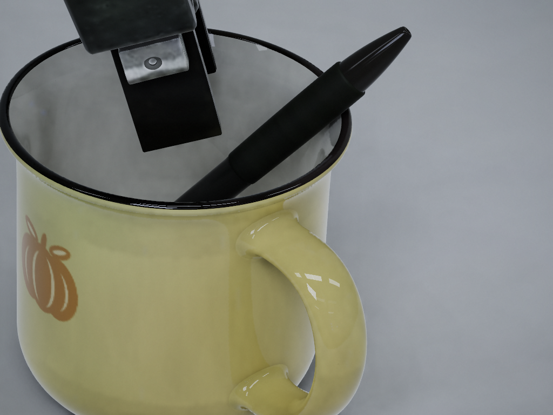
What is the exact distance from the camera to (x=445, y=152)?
63.7 cm

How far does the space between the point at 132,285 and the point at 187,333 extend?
0.068ft

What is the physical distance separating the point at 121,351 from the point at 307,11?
0.282m

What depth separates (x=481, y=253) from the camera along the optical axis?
585mm

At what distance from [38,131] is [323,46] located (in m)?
0.223

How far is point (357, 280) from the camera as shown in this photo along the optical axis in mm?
568

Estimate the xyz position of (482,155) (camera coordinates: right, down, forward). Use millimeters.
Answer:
(74, -19, 637)

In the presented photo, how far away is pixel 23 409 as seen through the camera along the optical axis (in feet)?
1.657

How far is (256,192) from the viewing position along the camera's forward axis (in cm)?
53.5

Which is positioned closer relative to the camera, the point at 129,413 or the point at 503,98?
the point at 129,413

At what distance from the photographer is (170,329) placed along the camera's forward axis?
1.531 ft

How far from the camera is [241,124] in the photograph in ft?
1.722

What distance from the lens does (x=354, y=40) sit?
70.3cm

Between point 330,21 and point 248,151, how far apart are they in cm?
23.8

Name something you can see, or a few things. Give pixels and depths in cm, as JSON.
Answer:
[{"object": "black pen", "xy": [246, 168], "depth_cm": 48.7}]

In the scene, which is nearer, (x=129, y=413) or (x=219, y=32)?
(x=129, y=413)

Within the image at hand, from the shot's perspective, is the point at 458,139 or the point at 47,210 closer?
the point at 47,210

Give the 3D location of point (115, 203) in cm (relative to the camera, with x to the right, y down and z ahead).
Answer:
(-4.0, -0.1, 44.1)
